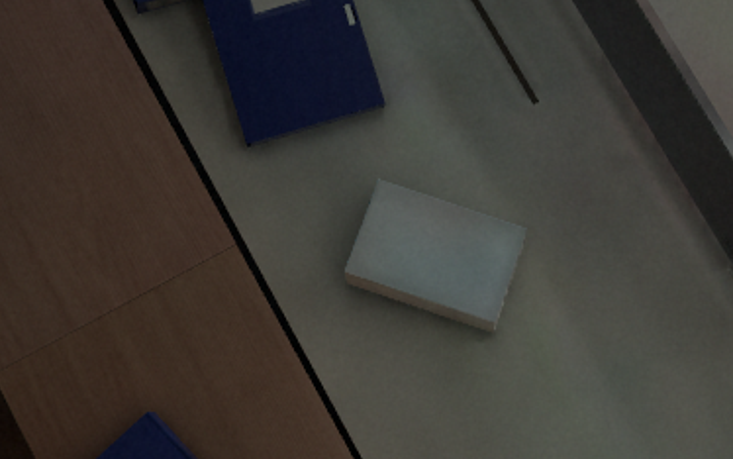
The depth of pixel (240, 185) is 2.8 m.
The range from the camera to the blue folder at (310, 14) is 2.8 m.
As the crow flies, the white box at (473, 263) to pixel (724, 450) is 0.5 m.
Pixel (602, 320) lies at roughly 2.7 m from the camera.
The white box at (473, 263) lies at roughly 2.6 m from the camera.
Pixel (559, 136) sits 2.8 m from the camera.
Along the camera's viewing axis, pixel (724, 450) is 2.6 m out.
